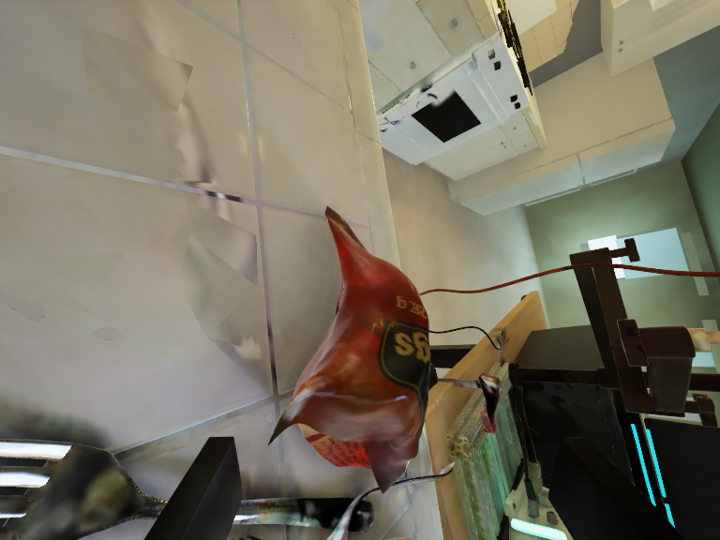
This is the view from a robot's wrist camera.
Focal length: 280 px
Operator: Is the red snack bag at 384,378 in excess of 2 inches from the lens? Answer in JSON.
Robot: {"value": true}
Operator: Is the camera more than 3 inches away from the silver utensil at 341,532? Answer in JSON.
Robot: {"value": true}
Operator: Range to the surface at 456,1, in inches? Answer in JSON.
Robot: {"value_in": 45.7}
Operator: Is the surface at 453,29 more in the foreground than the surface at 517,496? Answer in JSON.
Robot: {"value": false}
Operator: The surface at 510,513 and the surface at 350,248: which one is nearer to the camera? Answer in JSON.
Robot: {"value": "surface at 350,248"}
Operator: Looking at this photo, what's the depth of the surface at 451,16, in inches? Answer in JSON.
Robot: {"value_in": 48.0}
